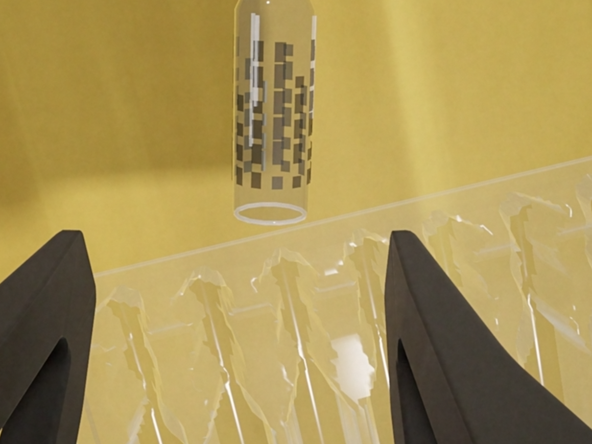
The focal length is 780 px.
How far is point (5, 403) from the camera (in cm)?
8.3
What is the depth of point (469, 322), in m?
0.084
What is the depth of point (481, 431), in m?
0.067
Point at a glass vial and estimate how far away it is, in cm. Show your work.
Location: (281, 177)
Edges: (234, 31), (315, 34)
Span in the image = √((315 - 234)² + (34 - 31)²) = 81 px
True span ≈ 1.7 cm
Distance = focal length · true span / span in the image = 780 · 1.7 / 81 = 16.4 cm
